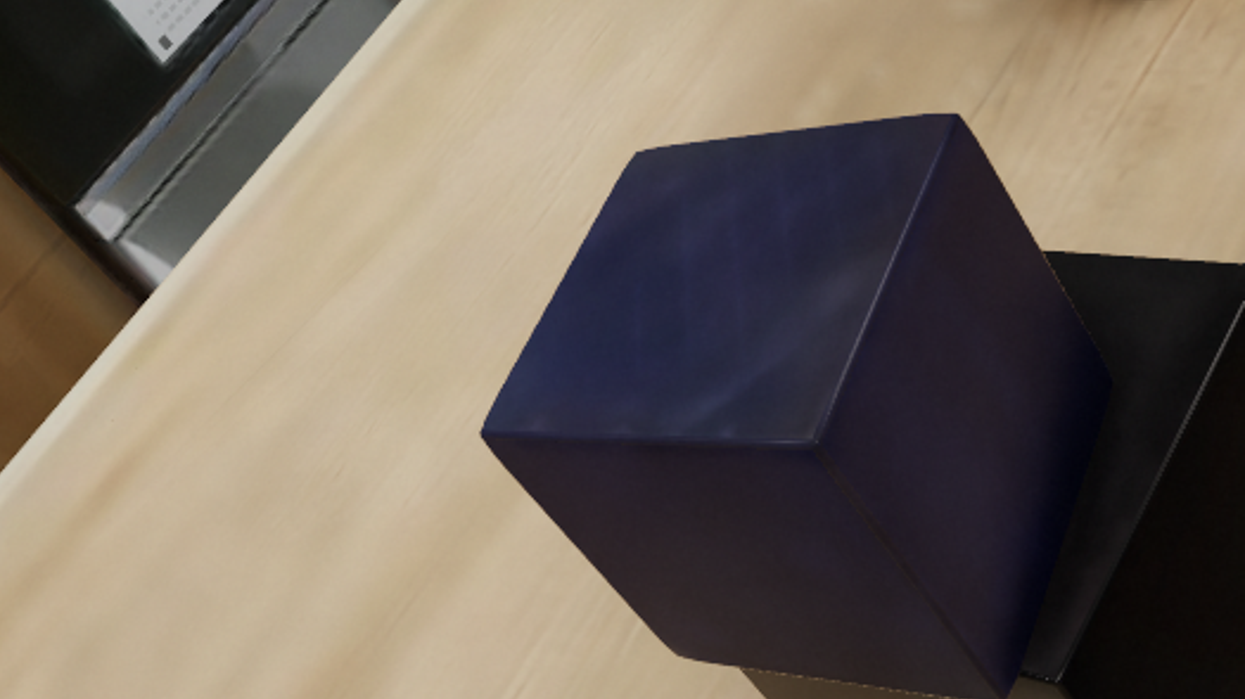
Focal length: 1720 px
**Question:** Does the dark blue block at <892, 501> measure less than 0.03 m from side to side? True or false?
**Answer:** false

